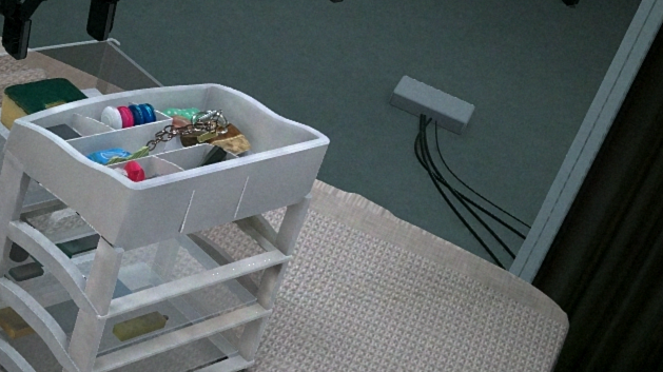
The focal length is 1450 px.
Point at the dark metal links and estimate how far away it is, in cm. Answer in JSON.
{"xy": [156, 135], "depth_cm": 115.8}
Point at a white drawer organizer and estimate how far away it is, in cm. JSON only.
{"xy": [67, 319], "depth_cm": 113.2}
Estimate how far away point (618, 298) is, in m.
1.713
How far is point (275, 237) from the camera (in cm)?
123.1
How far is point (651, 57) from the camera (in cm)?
166.2
